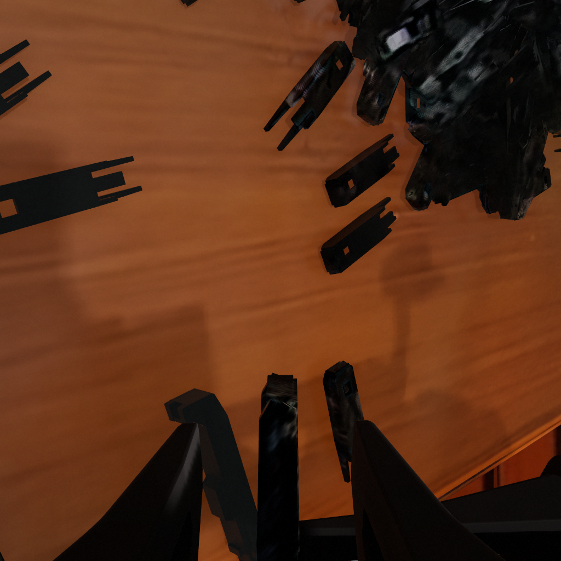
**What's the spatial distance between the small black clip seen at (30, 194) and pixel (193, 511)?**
5 inches

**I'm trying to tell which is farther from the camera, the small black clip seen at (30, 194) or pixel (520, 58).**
pixel (520, 58)

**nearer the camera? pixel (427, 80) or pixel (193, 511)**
pixel (193, 511)

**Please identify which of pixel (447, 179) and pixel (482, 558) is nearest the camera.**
pixel (482, 558)

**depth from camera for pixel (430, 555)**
3 inches

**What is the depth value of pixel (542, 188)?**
16 inches

